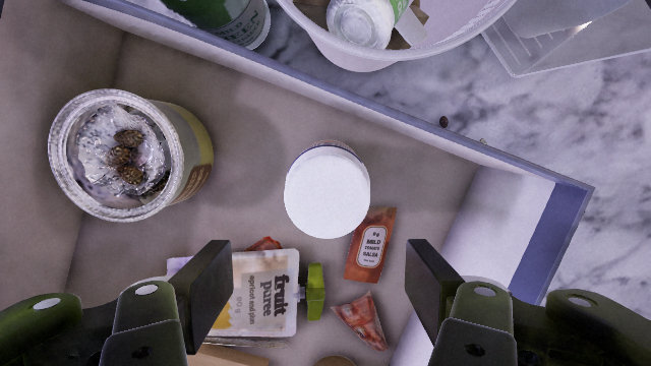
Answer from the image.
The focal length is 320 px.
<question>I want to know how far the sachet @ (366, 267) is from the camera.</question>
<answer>It's about 0.271 meters away.</answer>
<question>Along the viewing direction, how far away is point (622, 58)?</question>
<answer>Approximately 0.248 meters.</answer>
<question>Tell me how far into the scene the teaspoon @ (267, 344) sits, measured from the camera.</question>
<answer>It's about 0.291 meters away.</answer>
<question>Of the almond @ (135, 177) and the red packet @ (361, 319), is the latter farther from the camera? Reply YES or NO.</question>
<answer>YES</answer>
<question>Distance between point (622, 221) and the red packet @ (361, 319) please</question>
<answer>Approximately 0.234 meters.</answer>
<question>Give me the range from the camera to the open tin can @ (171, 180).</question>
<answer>0.211 meters, roughly.</answer>
